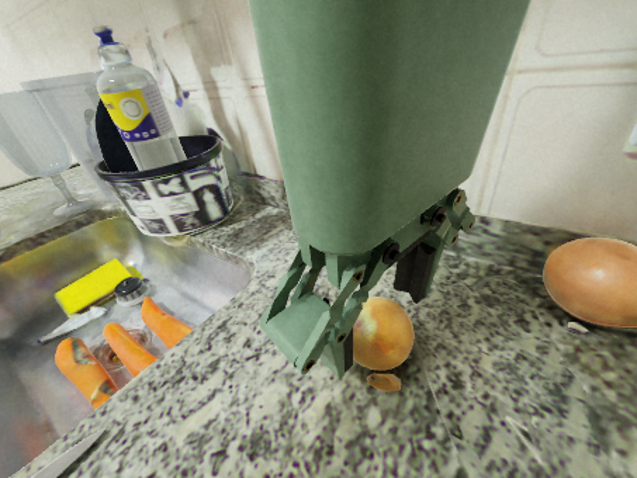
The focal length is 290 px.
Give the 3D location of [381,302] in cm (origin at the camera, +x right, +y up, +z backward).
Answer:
(4.2, -4.5, -19.7)

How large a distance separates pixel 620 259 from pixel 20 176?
1.917 metres

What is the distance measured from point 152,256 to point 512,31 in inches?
22.71

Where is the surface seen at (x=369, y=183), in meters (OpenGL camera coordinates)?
(0.014, 0.015, -0.087)

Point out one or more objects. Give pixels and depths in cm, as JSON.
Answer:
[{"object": "onion", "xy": [618, 281], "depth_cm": 19.2}, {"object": "orange carrot", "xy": [87, 370], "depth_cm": 33.2}, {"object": "clear detergent bottle", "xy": [138, 87], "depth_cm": 31.1}, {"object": "clear stemmed glass goblet", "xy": [31, 130], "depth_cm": 43.3}]

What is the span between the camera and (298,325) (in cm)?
13.4

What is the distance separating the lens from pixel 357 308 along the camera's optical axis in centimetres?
13.1

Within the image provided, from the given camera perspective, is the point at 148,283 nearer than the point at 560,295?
No

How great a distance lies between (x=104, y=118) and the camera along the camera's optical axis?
35.3cm

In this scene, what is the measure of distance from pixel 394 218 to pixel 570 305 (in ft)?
0.643

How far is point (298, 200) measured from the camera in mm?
99

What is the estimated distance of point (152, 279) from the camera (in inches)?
20.60

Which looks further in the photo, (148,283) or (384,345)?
(148,283)

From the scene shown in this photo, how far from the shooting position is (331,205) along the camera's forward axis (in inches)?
3.59

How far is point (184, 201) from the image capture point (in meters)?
0.375

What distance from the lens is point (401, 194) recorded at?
0.331 ft

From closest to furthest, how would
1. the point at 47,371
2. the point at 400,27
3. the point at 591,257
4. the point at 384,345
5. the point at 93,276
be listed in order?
the point at 400,27 → the point at 384,345 → the point at 591,257 → the point at 47,371 → the point at 93,276

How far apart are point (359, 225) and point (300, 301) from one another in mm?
64
